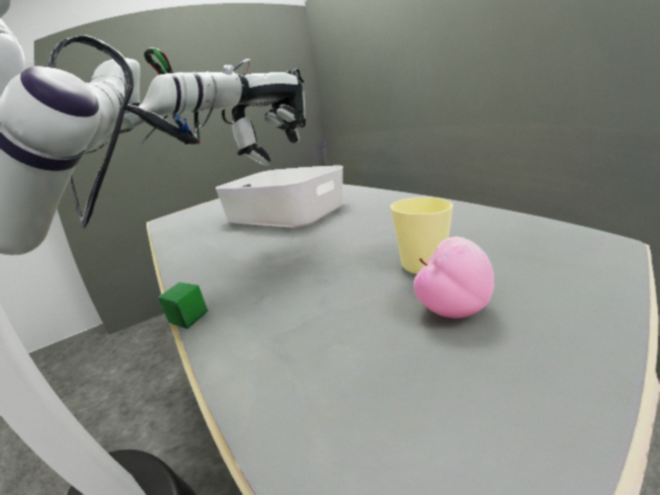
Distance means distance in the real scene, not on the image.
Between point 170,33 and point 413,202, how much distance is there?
6.411 ft

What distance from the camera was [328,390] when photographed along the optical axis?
219 mm

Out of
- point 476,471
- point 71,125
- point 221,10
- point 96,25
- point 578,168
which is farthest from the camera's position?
point 221,10

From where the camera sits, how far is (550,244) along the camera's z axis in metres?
0.380

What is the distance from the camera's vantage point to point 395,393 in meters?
0.206

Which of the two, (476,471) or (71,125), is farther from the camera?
(476,471)

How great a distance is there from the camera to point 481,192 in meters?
1.259

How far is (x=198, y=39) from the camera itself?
1.480 m

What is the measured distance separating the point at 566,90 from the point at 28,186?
1.339 meters

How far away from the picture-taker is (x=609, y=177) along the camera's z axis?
0.733 metres

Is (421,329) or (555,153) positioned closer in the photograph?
(421,329)

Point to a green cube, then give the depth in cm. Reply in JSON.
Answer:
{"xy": [177, 302], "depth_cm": 30.4}

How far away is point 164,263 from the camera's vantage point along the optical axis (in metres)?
0.527

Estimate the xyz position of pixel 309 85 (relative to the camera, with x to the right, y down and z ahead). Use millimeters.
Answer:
(-150, -1212, 2021)

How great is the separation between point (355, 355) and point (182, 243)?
526 mm

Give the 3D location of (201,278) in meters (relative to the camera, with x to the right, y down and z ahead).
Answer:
(-0.201, 0.049, 0.441)

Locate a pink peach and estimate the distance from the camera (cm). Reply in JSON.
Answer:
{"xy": [446, 278], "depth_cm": 24.6}

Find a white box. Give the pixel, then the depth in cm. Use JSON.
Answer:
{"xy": [267, 204], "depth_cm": 60.6}

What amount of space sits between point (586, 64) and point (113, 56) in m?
1.289

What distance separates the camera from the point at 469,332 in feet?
0.830
